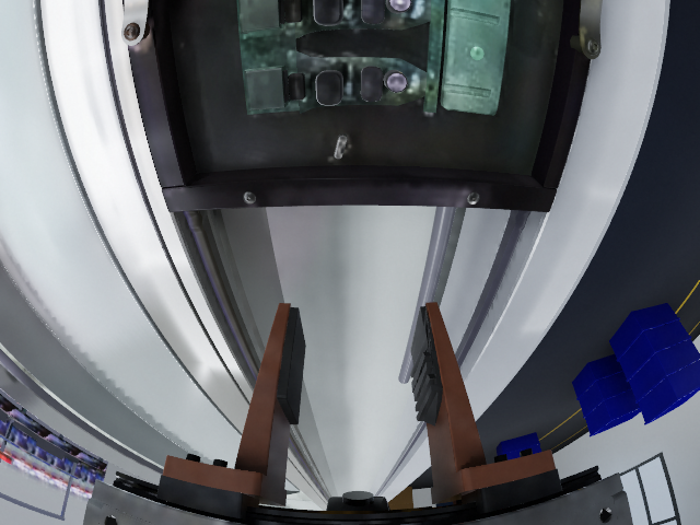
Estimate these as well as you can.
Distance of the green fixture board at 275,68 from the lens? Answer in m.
0.087 m
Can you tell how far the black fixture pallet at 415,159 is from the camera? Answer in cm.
11.9 cm
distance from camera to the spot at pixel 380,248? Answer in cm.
29.3 cm
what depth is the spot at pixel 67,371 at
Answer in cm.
22.1 cm
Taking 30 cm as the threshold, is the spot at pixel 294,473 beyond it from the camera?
Yes
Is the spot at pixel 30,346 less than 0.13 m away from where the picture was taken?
No
